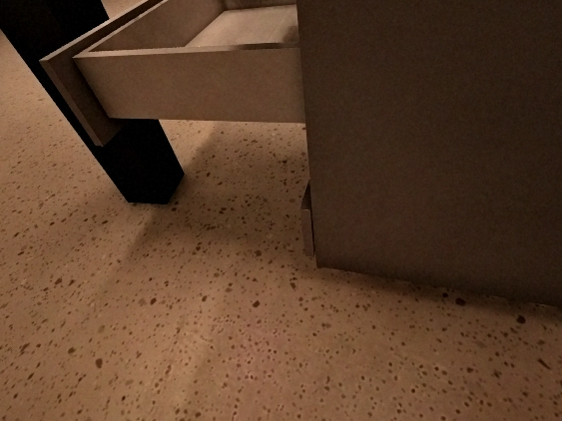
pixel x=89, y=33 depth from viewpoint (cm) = 47.8
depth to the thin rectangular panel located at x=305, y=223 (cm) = 53.7
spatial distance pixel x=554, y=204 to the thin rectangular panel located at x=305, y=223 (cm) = 33.5
